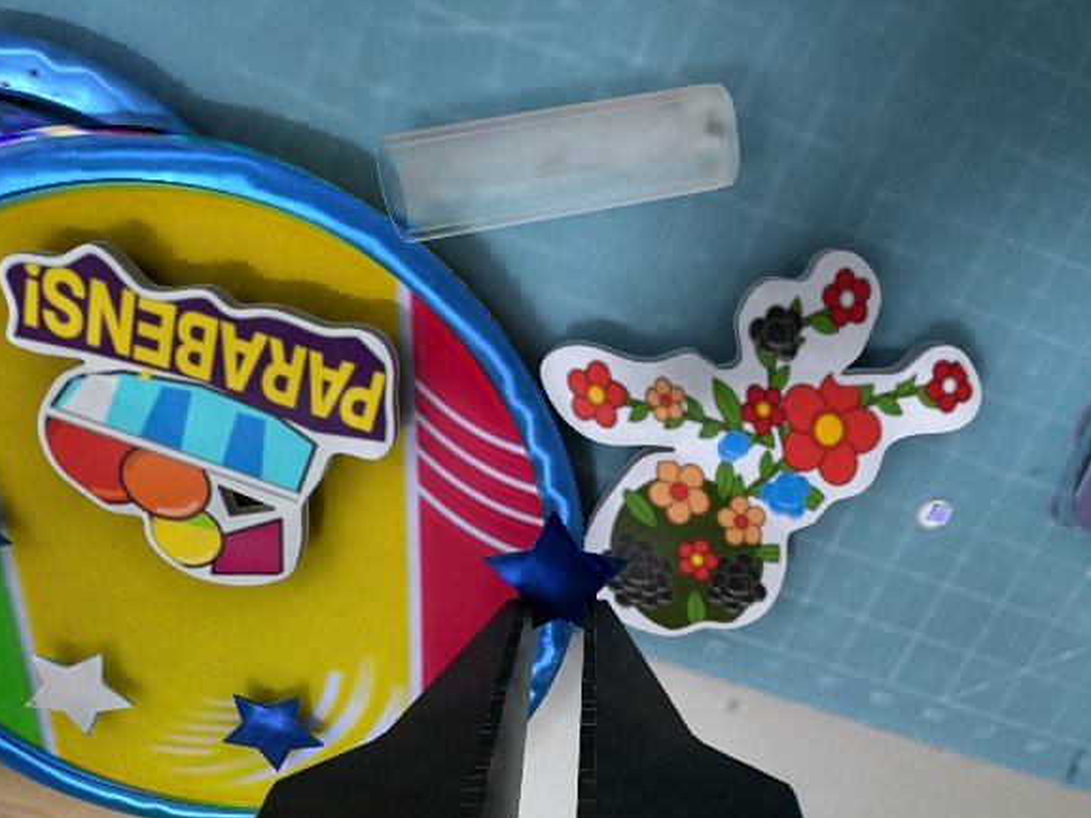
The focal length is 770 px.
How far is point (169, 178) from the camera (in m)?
0.09
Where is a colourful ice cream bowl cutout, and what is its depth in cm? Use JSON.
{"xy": [175, 364], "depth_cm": 9.7}
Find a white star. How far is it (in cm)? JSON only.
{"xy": [71, 684], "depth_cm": 11.9}
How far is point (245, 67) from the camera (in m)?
0.10
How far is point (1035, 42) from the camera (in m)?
0.10
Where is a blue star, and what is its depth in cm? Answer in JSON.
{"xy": [559, 567], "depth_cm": 7.8}
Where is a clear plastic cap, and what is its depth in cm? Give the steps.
Position in the image: (625, 131)
Endpoints: (382, 191), (736, 132)
Size in the image = √((736 - 382)² + (191 - 132)²) = 359 px
True size ≈ 4.2 cm
Depth = focal length · true size / size in the image = 770 · 4.2 / 359 = 9.0 cm
